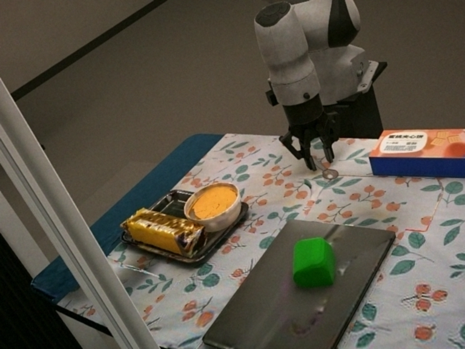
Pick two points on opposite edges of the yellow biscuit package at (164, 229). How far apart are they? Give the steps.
Physical size ≈ 6.8 cm
Edge pixels: (158, 247), (169, 215)
Size in pixels = √((169 − 158)² + (247 − 215)²) = 34 px
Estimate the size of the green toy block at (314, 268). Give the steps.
Physical size ≈ 7.8 cm
Edge pixels: (314, 238), (314, 287)
Size in pixels = 287 − 238 = 49 px
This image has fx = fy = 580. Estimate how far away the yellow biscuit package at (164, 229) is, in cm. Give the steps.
Depth = focal length × physical size / size in pixels = 580 × 6.8 / 34 = 116.0 cm
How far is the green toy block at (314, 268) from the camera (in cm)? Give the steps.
Depth = focal length × physical size / size in pixels = 580 × 7.8 / 49 = 92.3 cm
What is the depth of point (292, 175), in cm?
125.5
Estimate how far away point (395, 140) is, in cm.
114.4
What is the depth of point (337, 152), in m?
1.27
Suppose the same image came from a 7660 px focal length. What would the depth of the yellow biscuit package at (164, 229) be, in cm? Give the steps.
Depth = focal length × physical size / size in pixels = 7660 × 6.8 / 34 = 1532.0 cm
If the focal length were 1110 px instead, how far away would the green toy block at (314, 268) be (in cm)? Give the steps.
Depth = focal length × physical size / size in pixels = 1110 × 7.8 / 49 = 176.7 cm
